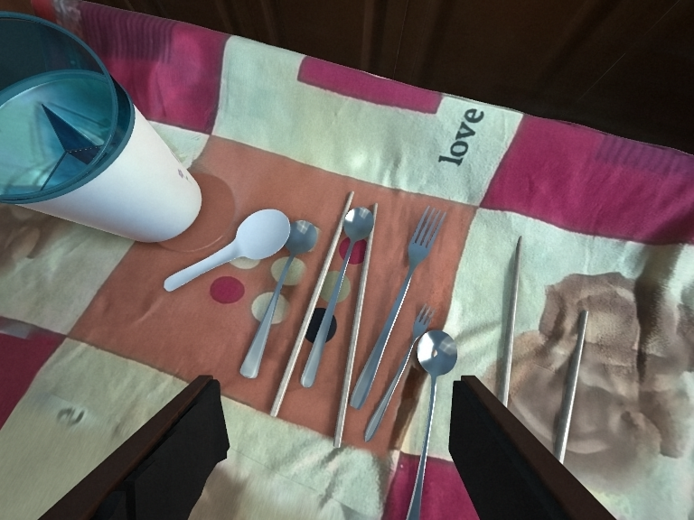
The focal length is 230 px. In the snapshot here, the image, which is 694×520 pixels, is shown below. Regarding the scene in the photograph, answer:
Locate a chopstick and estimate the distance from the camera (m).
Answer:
(510, 341), 0.230 m

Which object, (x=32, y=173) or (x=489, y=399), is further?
(x=32, y=173)

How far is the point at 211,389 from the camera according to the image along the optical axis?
68 millimetres

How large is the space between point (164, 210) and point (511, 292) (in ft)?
1.209

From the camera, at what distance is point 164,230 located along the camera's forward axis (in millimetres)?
247

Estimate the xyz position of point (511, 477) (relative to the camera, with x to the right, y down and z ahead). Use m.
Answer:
(0.033, 0.043, 0.046)

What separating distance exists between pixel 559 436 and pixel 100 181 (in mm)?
436

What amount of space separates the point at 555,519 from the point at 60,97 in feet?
1.246

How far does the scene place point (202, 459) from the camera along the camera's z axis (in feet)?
0.208

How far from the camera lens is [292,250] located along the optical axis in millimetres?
257

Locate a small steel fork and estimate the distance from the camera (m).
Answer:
[371, 430], 0.211 m

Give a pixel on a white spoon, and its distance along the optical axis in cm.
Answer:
[249,239], 26.4 cm

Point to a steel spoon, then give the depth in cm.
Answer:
[304, 234], 26.7 cm

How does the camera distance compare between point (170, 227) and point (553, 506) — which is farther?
point (170, 227)

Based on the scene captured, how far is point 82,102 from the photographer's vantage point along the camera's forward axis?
211 millimetres

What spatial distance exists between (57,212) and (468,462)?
0.297 m

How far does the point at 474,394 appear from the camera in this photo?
0.064 metres

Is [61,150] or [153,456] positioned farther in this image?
[61,150]

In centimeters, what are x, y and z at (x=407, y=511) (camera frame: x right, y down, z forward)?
(5.1, 21.1, 19.3)

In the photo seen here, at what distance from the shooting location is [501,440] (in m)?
0.051

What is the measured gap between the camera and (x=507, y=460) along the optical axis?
0.047 m
